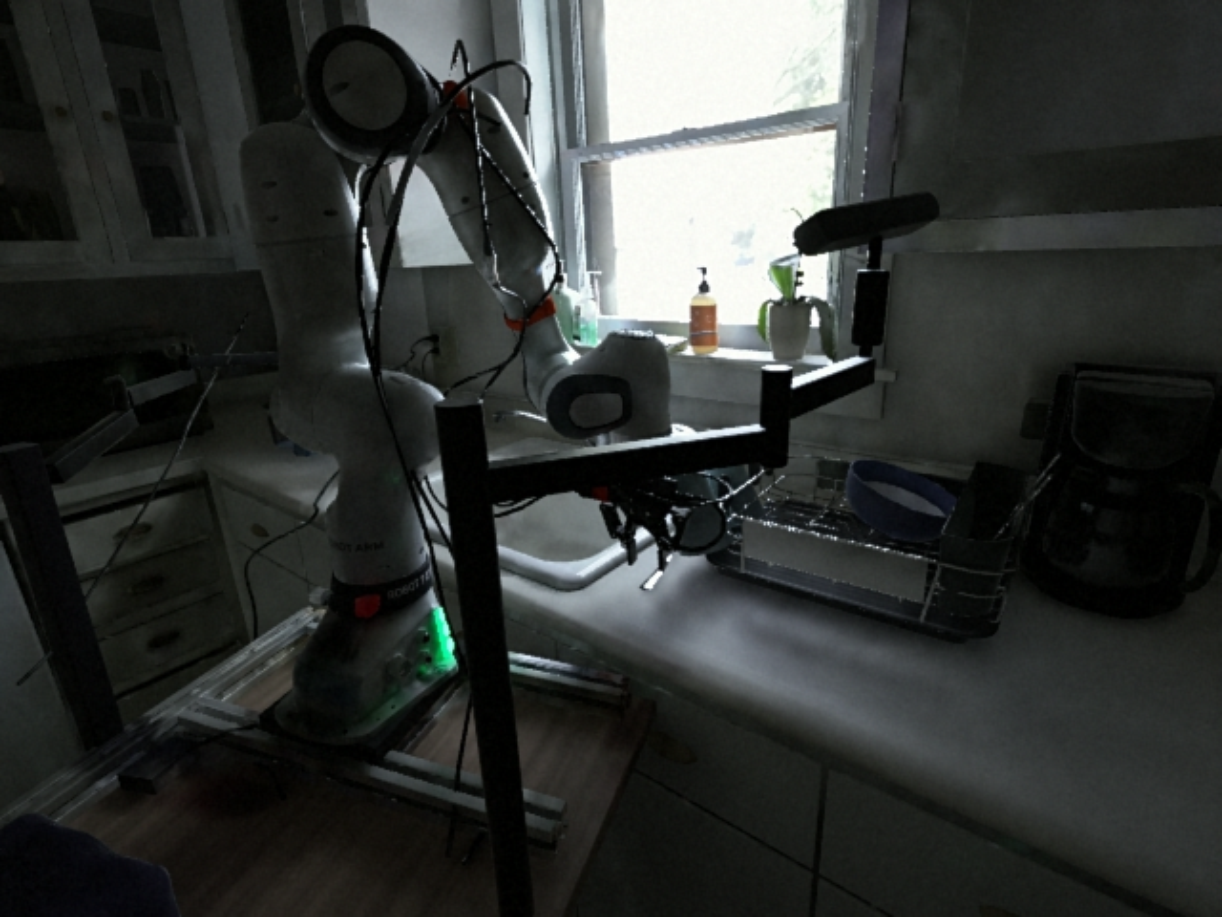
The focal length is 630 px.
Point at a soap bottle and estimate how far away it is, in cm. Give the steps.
Position in the image: (709, 308)
Endpoints: (703, 292), (703, 353)
Size in pixels = 353 − 292 = 61 px
Actual size ≈ 12.6 cm
Distance from the camera = focal length × actual size ÷ size in pixels = 630 × 12.6 ÷ 61 = 130.1 cm
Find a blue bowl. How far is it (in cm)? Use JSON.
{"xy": [898, 526], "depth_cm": 89.2}
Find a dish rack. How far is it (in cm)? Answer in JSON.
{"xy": [894, 579], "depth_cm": 77.8}
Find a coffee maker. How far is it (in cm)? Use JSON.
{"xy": [1119, 554], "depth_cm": 80.0}
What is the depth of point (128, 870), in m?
0.50
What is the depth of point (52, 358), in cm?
157.2
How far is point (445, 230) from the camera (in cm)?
148.9
